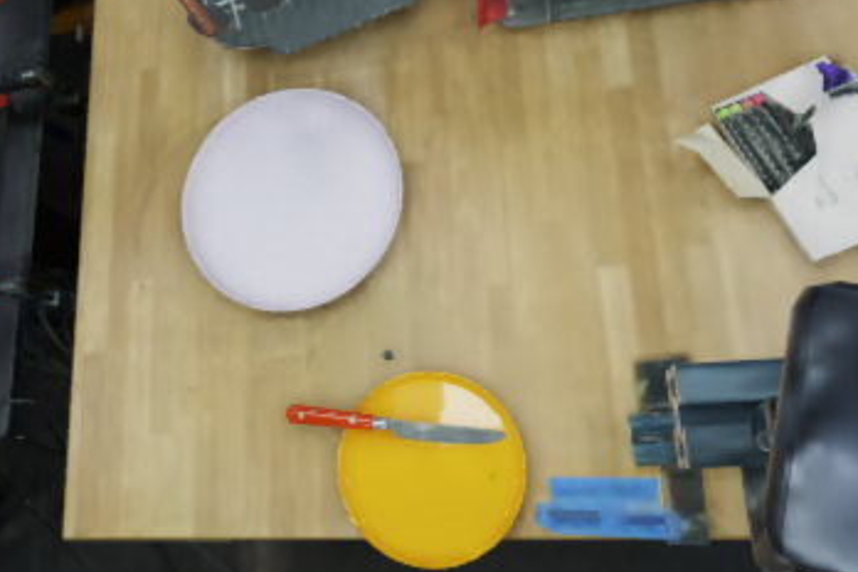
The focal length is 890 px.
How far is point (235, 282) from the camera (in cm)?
94.5
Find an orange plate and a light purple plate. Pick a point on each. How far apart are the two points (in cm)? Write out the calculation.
Orange plate: pixel (415, 479), depth ~ 83.6 cm
Light purple plate: pixel (282, 178), depth ~ 96.2 cm
Offset in the image plane ~ 31.8 cm
Depth offset = 96.2 - 83.6 = 12.6 cm
Total distance = sqrt(offset in the image plane**2 + depth offset**2) = sqrt(31.8**2 + 12.6**2) = 34.2 cm
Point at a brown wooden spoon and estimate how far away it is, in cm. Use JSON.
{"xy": [208, 23], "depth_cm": 71.6}
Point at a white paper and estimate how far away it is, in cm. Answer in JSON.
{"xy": [800, 99], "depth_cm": 82.3}
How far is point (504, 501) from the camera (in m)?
0.81
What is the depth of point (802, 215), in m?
0.79
